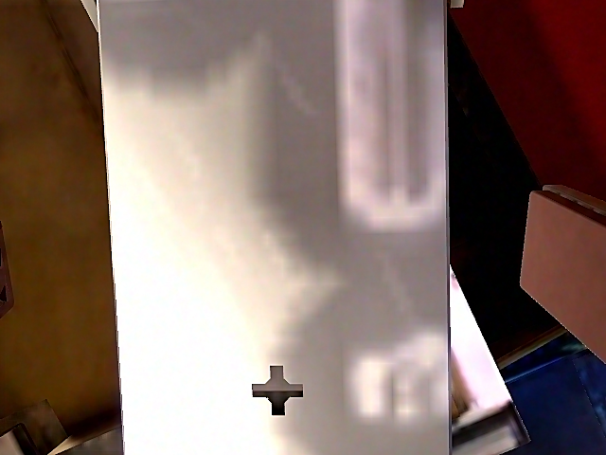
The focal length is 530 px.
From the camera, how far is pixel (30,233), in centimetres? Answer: 31 centimetres
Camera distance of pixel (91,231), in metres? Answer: 0.31 metres
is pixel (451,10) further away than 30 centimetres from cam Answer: yes
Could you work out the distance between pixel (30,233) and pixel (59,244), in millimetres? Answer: 19 millimetres
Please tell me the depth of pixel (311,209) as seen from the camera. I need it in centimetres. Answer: 14 centimetres
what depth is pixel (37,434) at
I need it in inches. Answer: 13 inches
